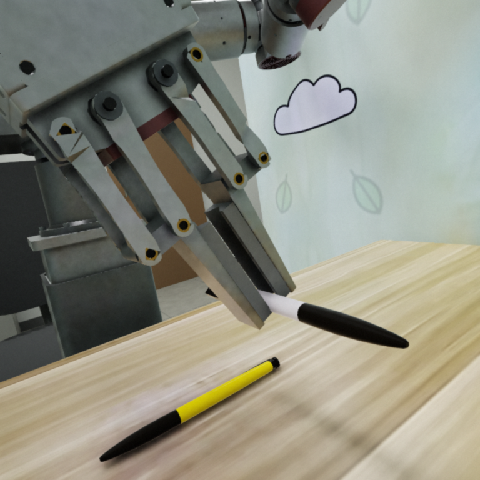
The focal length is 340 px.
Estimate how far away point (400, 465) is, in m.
0.174
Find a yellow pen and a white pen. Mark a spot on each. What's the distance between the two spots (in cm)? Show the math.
Yellow pen: at (160, 425), depth: about 22.2 cm
White pen: at (361, 332), depth: about 13.4 cm
Difference across the image: about 13.1 cm
Depth difference = 22.2 - 13.4 = 8.8 cm
Distance = sqrt(difference across the image^2 + depth difference^2) = sqrt(13.1^2 + 8.8^2) = 15.8 cm
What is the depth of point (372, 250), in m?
0.600
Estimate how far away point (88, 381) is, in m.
0.311
